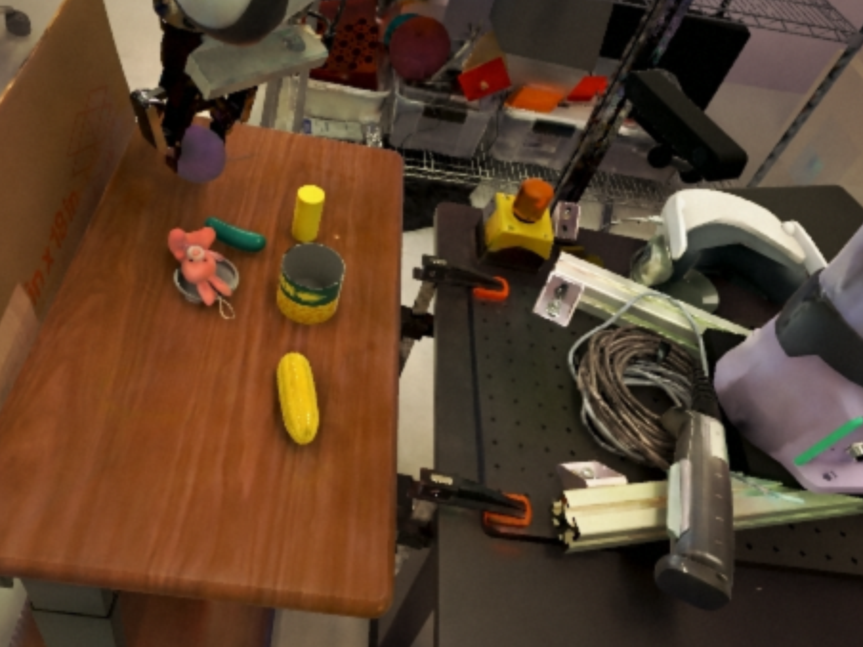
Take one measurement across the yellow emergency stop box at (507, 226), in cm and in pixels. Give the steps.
True size: about 9.2 cm
Opposite edges: (475, 226), (551, 226)
Size in the image = 551 - 475 = 76 px
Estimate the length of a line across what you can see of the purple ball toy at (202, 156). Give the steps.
True size: about 6.1 cm
Opposite edges: (196, 182), (209, 128)
Size in the image = sqrt((209 - 196)^2 + (182 - 128)^2) = 56 px
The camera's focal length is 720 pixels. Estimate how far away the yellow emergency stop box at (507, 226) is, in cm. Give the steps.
Depth = focal length * true size / size in the image = 720 * 9.2 / 76 = 87.2 cm
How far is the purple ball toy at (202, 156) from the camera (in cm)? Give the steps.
Depth = focal length * true size / size in the image = 720 * 6.1 / 56 = 78.4 cm
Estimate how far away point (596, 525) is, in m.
0.595
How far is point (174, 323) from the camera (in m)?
0.711
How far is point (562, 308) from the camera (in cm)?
81.0
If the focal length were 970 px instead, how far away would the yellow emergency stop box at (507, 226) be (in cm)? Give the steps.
Depth = focal length * true size / size in the image = 970 * 9.2 / 76 = 117.4 cm
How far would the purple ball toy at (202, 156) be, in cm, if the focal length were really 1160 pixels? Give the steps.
Depth = focal length * true size / size in the image = 1160 * 6.1 / 56 = 126.4 cm
